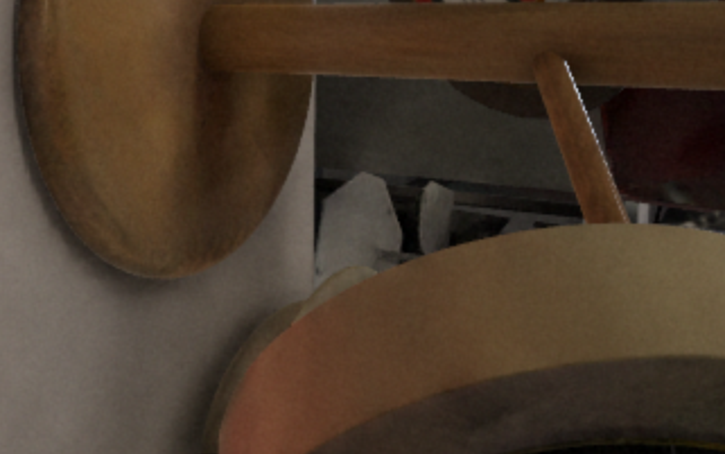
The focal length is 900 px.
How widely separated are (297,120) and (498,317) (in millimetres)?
253

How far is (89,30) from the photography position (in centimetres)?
24.5

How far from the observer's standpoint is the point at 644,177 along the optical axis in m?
1.063

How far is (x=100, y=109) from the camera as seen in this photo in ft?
0.835

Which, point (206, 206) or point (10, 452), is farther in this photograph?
point (206, 206)

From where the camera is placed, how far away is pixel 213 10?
29.7 centimetres

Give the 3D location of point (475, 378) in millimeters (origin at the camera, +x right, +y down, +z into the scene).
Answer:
(14, 19, 120)

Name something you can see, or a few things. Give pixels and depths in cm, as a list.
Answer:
- cream tape roll (488, 348): 12.2 cm

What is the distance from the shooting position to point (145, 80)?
0.272 m

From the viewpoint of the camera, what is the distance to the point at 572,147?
0.225 m

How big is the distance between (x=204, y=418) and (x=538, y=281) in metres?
0.253

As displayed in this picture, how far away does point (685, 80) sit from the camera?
24.4 centimetres

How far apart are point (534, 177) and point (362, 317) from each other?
1023 millimetres

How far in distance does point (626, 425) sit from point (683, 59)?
0.453 ft

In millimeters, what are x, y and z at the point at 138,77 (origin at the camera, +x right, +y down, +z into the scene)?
(-69, -46, 269)

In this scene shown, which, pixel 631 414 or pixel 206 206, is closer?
pixel 631 414

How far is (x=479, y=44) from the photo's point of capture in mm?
259
